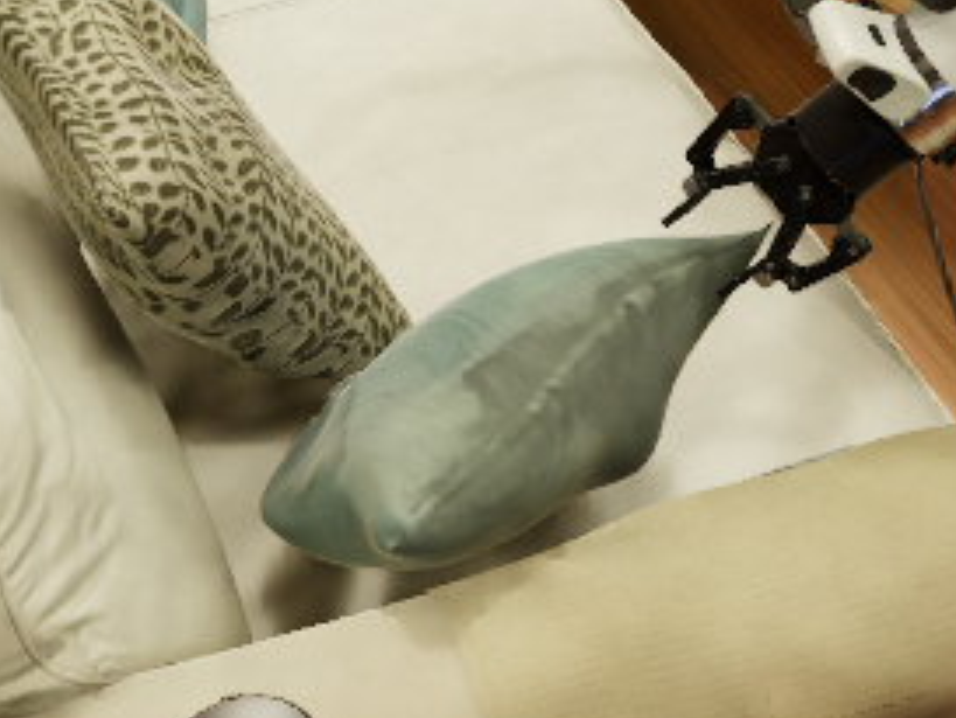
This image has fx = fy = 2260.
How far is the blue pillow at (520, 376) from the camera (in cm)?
161.0
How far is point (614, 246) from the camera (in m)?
1.616
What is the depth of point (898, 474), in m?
1.528
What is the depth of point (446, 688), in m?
1.418
